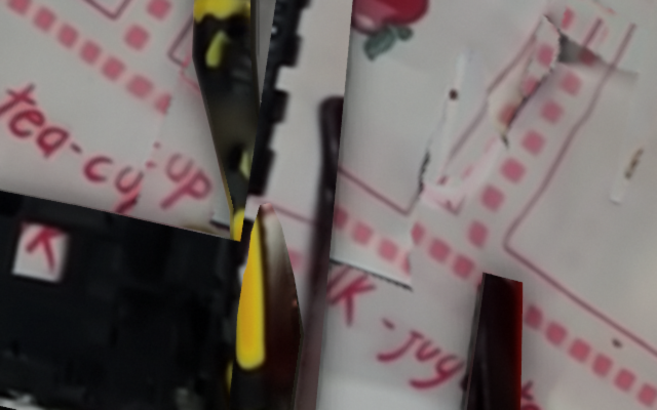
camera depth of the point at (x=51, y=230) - 156 millimeters.
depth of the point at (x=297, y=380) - 157 millimeters.
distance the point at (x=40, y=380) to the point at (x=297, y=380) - 53 millimeters.
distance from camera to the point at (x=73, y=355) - 158 millimeters.
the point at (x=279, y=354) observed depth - 153 millimeters.
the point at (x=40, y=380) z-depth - 158 millimeters.
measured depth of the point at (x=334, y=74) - 156 millimeters.
